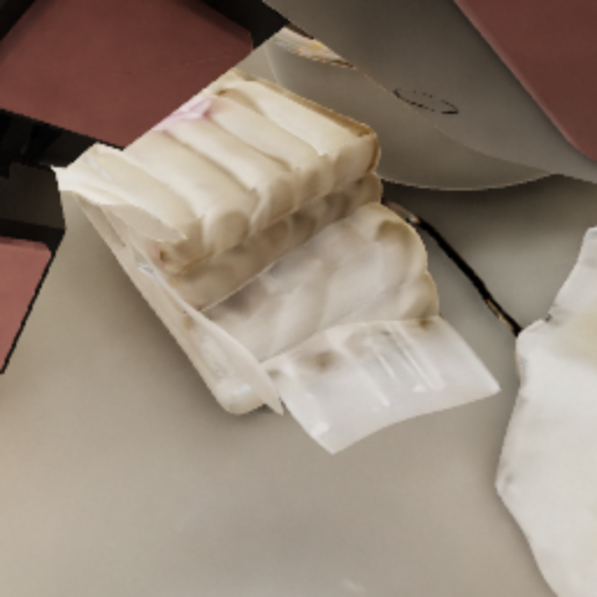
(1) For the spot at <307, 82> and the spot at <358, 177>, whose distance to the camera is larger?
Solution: The spot at <307, 82> is the farther one.
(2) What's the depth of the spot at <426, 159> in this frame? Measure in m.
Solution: I'd say 0.282 m.
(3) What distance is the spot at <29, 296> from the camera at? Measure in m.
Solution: Maybe 0.104 m.
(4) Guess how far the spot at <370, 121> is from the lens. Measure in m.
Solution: 0.275 m.
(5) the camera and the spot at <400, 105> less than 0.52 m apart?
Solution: Yes
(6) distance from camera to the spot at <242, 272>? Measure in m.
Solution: Somewhere near 0.209 m.
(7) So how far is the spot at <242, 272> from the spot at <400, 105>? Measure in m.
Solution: 0.103 m
